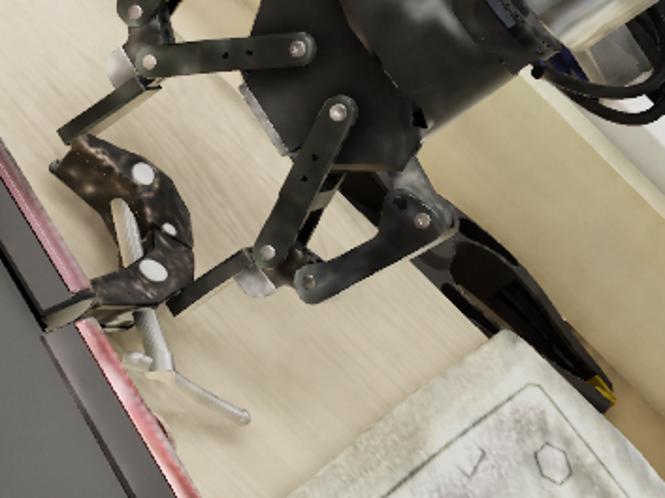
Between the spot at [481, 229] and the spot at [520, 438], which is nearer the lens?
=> the spot at [520, 438]
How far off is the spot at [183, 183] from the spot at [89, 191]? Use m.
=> about 0.07 m
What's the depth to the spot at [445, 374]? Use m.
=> about 1.46 m
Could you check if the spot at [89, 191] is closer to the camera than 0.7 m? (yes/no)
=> no
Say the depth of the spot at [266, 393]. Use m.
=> about 1.39 m
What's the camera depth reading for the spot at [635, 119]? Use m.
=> about 1.38 m
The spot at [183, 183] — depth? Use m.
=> about 1.42 m
